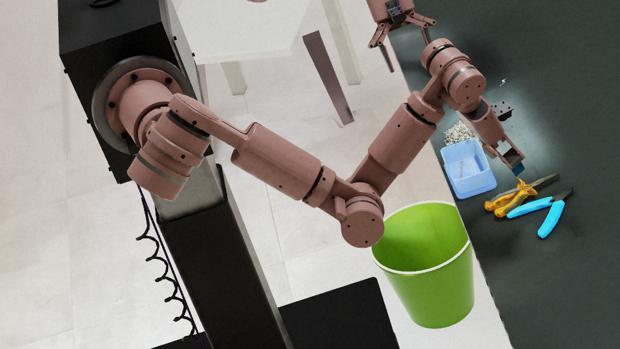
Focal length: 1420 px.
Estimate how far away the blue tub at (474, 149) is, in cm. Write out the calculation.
Real size ~ 7.4 cm
Edge pixels: (448, 172), (486, 159)
Apparent size = sqrt((486 - 448)**2 + (172 - 159)**2) = 40 px
Depth = focal length * real size / apparent size = 1420 * 7.4 / 40 = 262.7 cm
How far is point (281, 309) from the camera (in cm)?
325.9
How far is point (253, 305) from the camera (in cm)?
279.2
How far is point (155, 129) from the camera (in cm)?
211.5
